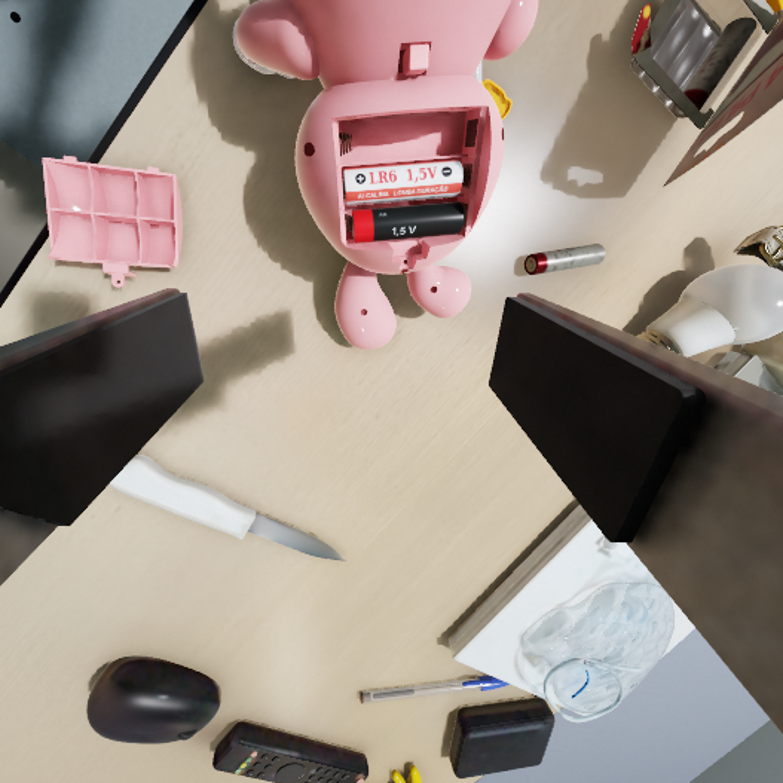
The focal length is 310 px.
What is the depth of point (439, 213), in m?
0.138
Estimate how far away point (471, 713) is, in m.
0.338
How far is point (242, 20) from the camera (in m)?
0.122
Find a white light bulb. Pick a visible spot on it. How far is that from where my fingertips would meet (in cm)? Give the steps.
Where the fingertips would meet: pixel (346, 340), depth ≈ 9.3 cm
White light bulb: pixel (777, 302), depth ≈ 19.2 cm
Forward = object depth - fingertip depth = 19.2 - 9.3 = 9.9 cm
Right of the fingertips ≈ 26.2 cm
Down from the fingertips ≈ -2.6 cm
Straight-line distance = √(forward² + right² + down²) = √(9.9² + 26.2² + (-2.6)²) = 28.1 cm
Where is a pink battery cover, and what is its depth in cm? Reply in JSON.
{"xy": [101, 202], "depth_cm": 16.5}
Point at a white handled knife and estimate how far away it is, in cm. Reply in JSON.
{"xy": [152, 491], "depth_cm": 21.0}
